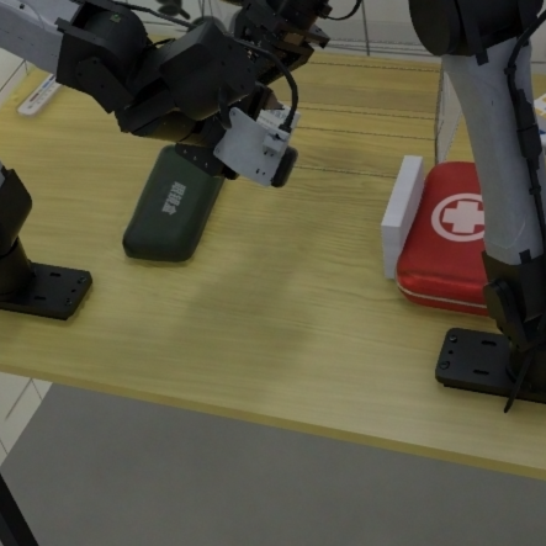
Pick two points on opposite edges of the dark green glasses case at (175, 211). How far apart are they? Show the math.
True size ≈ 9.0 cm
Opposite edges: (140, 196), (205, 224)
Size in pixels = √((205 − 140)² + (224 − 196)²) = 71 px
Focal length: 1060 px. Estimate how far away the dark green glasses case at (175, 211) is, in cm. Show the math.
Depth = focal length × true size / size in pixels = 1060 × 9.0 / 71 = 134.4 cm
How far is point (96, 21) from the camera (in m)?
0.97
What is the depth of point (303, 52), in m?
1.14
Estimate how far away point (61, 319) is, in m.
1.24
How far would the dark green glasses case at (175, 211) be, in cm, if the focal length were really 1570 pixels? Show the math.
Depth = focal length × true size / size in pixels = 1570 × 9.0 / 71 = 199.0 cm
